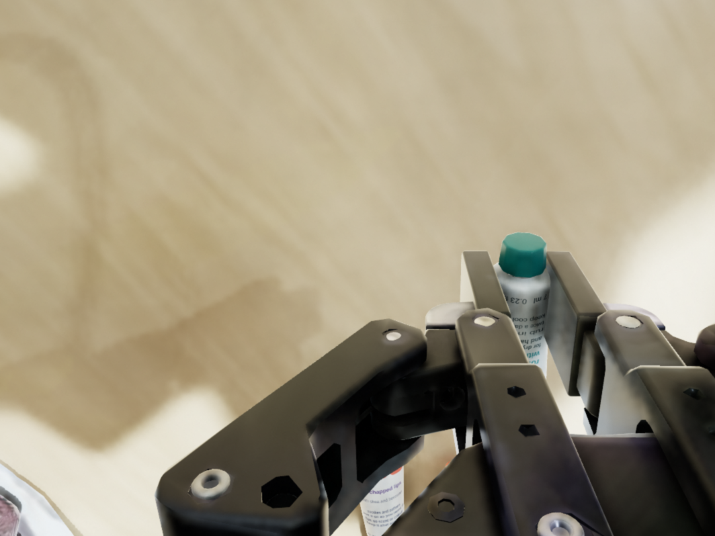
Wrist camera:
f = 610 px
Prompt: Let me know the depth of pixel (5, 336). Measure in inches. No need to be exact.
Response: About 11 inches from the camera.

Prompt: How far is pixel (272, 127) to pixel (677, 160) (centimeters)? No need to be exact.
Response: ~15 centimeters

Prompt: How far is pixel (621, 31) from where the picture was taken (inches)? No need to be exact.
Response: About 8 inches.

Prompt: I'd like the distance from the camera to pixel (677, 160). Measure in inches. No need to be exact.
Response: Estimated at 9 inches.

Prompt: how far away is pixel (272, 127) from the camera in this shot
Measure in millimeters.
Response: I'd estimate 222 millimeters.

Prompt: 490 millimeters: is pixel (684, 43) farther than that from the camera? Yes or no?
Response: No.

